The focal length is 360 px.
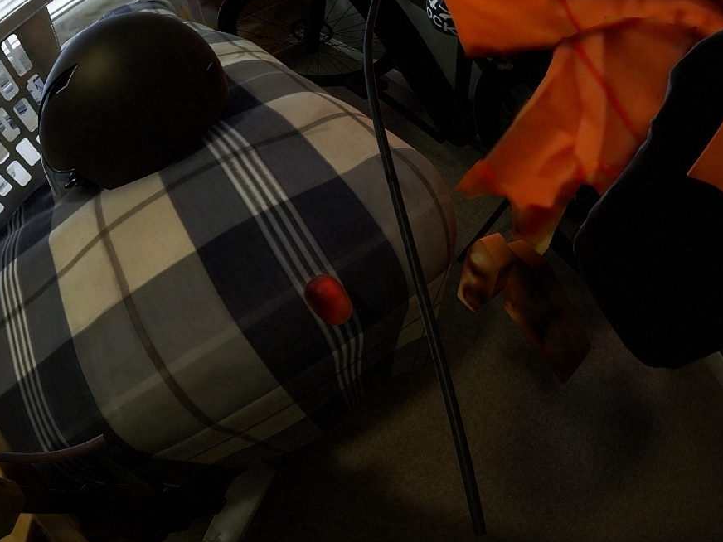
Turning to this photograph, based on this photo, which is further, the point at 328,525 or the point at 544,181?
the point at 328,525

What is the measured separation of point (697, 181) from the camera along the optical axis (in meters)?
0.17

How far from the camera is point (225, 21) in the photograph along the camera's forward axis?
3.230 feet

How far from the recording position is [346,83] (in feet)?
2.95

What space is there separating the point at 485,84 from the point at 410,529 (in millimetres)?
1009

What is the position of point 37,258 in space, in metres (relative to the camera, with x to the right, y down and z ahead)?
(-0.368, -0.015, 0.297)

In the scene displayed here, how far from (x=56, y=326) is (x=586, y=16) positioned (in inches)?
24.82

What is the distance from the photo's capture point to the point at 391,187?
129mm

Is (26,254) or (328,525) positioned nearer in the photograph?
(26,254)

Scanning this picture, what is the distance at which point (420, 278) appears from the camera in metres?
0.12

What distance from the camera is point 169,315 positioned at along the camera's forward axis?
280 millimetres

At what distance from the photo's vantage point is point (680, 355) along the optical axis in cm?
26.5

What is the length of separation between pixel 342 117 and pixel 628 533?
117.1cm

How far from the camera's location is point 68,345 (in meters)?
0.26

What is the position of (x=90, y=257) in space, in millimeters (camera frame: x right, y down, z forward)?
(-270, -14, 293)

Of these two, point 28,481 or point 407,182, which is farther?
point 407,182

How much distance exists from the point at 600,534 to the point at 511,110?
1046 millimetres
